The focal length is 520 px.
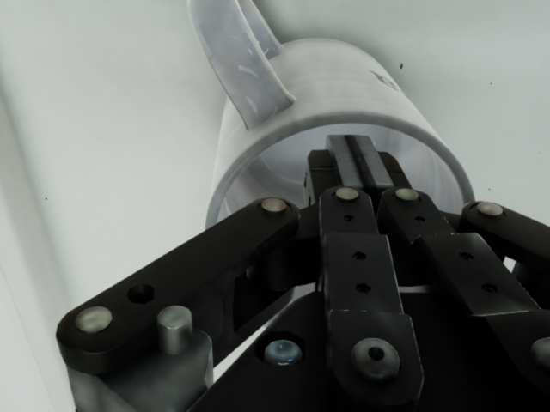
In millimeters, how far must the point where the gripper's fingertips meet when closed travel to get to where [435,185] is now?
37

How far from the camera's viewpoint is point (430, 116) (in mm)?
239

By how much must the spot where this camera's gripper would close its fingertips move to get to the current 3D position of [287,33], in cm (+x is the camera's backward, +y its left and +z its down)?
(-4.9, 1.7, -5.9)

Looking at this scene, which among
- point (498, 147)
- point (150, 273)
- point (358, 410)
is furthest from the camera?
point (498, 147)

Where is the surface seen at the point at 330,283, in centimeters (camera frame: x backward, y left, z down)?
(-9.0, -1.0, 1.3)

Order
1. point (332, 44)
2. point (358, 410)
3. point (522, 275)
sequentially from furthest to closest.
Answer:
1. point (332, 44)
2. point (522, 275)
3. point (358, 410)

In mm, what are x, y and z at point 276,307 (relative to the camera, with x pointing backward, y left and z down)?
(-125, 0, 24)

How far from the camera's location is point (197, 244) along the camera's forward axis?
10.8 centimetres

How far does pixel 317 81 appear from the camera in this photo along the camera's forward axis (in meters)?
0.164

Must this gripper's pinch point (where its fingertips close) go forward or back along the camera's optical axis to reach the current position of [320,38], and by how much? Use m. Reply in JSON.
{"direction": "forward", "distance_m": 0.050}

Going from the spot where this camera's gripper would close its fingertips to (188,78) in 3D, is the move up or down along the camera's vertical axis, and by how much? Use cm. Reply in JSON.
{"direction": "up", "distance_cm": 4.2}

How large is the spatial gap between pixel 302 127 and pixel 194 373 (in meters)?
0.074

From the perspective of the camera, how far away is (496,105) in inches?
9.33

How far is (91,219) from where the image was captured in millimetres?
260

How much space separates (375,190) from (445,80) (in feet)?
0.394

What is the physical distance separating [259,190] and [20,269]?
118mm

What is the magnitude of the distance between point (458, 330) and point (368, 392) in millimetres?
30

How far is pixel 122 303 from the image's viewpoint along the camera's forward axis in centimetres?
9.1

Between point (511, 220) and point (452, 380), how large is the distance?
0.173 ft

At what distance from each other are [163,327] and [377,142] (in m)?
0.169

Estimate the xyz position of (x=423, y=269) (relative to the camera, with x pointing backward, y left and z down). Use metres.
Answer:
(-0.103, -0.029, 0.012)

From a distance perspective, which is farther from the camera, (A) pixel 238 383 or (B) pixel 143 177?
(B) pixel 143 177

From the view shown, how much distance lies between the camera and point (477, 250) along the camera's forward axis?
10.0 centimetres

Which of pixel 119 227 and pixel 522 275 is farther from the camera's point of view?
pixel 119 227

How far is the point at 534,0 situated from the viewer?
0.707 ft

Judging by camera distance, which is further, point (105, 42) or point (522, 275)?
point (105, 42)

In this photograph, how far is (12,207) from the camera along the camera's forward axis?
0.233m
